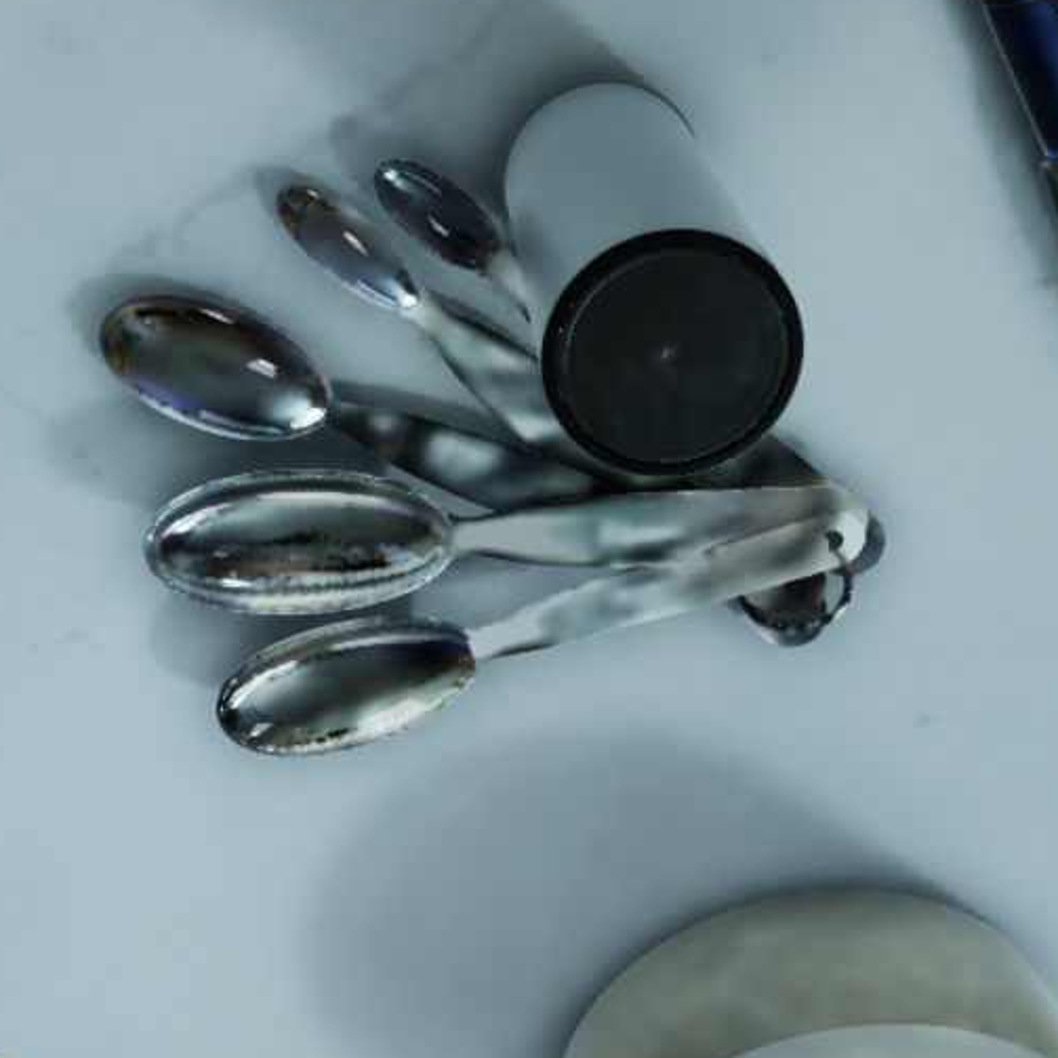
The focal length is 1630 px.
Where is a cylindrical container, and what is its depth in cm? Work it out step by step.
Location: (711, 329)
Edges: (532, 330), (747, 222)
Size in the image = √((747 − 532)² + (330 − 222)²) = 241 px
Actual size ≈ 3.0 cm
Depth = focal length × actual size ÷ size in the image = 1630 × 3.0 ÷ 241 = 20.3 cm
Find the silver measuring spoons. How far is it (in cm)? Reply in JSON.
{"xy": [207, 356], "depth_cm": 27.1}
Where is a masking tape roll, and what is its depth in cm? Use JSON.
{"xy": [640, 1050], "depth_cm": 32.7}
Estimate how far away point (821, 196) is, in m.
0.272
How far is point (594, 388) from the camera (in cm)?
19.9
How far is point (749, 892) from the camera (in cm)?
34.1
